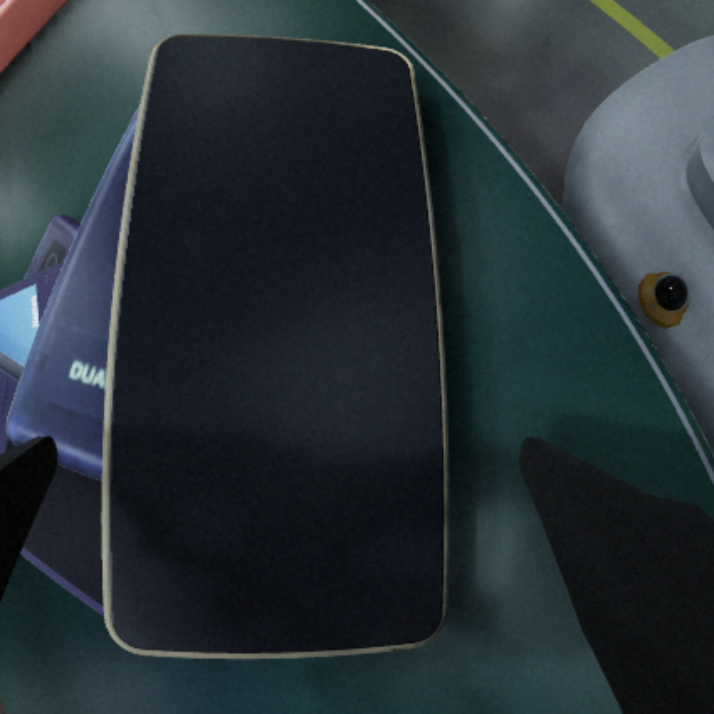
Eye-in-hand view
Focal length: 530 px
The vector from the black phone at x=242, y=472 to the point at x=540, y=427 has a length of 6.5 centimeters.
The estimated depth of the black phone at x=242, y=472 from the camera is 9.6 centimeters.
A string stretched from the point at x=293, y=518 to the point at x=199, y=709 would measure 9.2 centimeters.
